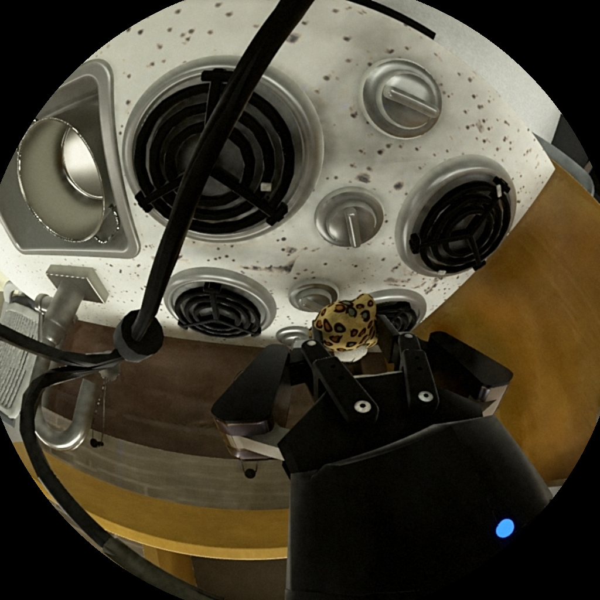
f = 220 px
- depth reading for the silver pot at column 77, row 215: 141 millimetres
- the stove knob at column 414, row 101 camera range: 68 millimetres
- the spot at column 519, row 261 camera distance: 141 millimetres
